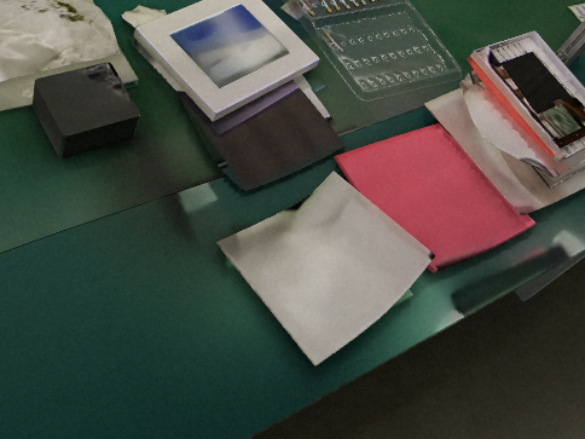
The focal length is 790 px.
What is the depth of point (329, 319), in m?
1.357
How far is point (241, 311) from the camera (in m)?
1.346
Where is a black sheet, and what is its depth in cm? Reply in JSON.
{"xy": [239, 149], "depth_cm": 152.1}
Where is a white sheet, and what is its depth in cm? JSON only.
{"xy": [335, 237], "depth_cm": 145.4}
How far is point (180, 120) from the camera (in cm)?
153.4
